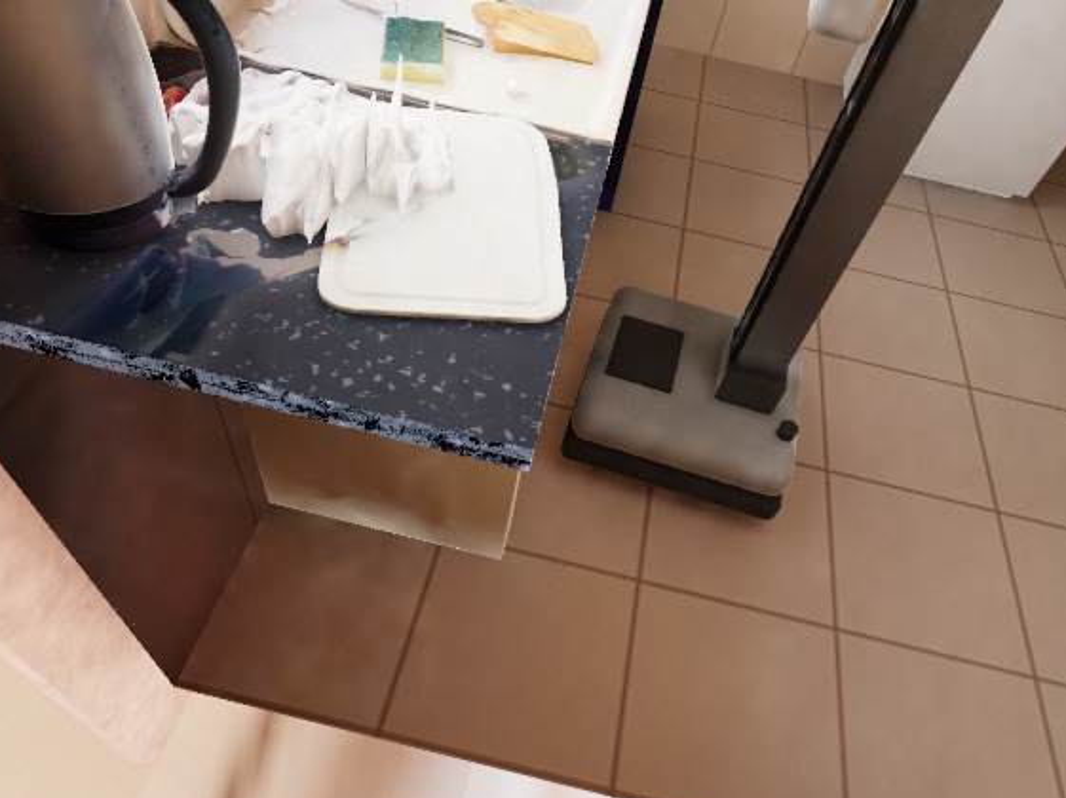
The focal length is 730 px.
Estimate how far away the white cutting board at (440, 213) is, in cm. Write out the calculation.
Physical size ≈ 21.4 cm
Opposite edges: (331, 208), (560, 220)
Size in pixels = √((560 - 331)² + (220 - 208)²) = 229 px
Depth = focal length · physical size / size in pixels = 730 · 21.4 / 229 = 68.2 cm
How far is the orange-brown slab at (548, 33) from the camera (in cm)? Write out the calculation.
Physical size ≈ 14.5 cm
Opposite edges: (484, 25), (592, 39)
Size in pixels = √((592 - 484)² + (39 - 25)²) = 109 px
Depth = focal length · physical size / size in pixels = 730 · 14.5 / 109 = 97.1 cm
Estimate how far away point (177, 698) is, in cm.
147.8
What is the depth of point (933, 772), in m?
1.35
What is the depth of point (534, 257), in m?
0.66
